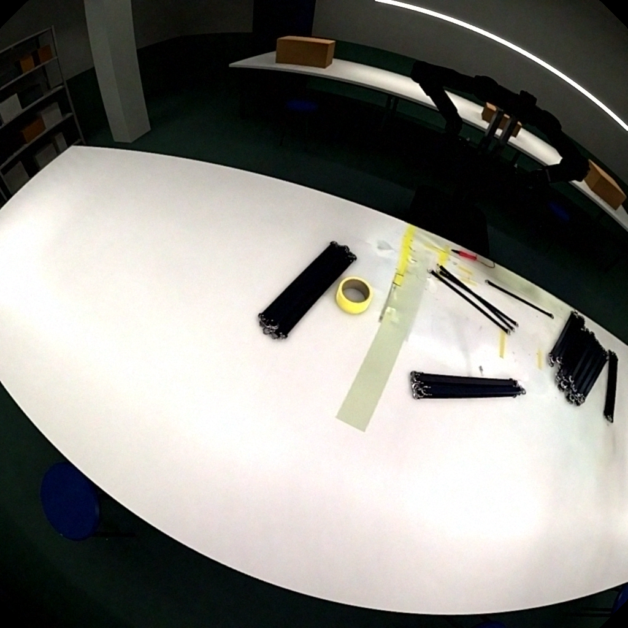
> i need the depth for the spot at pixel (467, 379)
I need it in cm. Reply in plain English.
Looks like 72.9 cm.
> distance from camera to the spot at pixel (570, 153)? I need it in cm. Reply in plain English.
Close to 89.0 cm.
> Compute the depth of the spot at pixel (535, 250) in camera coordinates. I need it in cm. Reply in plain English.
Depth: 230.7 cm.
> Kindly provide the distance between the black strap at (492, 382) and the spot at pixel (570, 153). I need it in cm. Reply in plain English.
Approximately 124.8 cm.
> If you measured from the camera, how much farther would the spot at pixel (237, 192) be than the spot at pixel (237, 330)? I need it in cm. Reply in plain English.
28.3 cm behind.
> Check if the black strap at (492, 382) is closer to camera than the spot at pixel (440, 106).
yes
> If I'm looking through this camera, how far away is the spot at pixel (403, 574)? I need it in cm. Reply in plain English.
The depth is 47.0 cm.
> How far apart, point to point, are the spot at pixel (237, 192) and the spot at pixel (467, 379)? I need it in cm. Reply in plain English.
Best guess: 101.8 cm.
